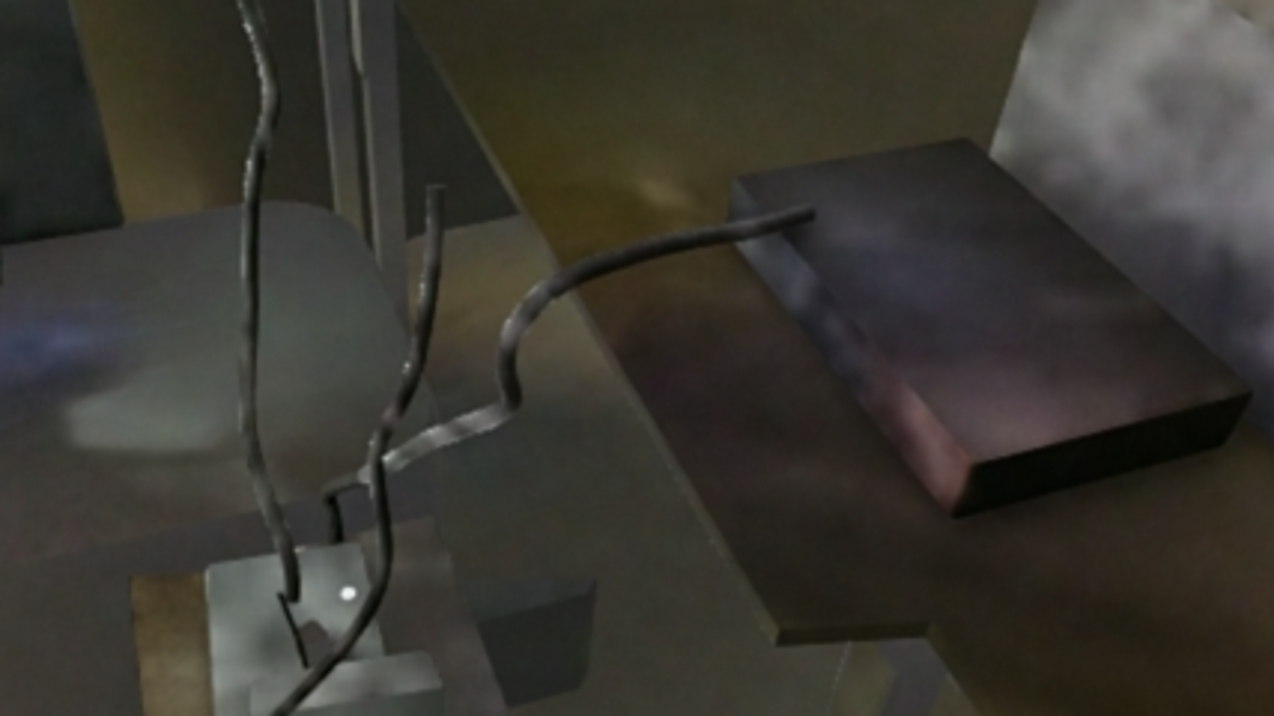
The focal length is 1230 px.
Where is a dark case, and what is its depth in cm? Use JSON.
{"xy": [1024, 365], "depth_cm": 54.4}
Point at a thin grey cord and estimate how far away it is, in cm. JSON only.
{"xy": [595, 267], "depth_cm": 54.8}
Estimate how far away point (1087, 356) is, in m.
0.550
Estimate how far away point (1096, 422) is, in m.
0.518
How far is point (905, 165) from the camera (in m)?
0.665
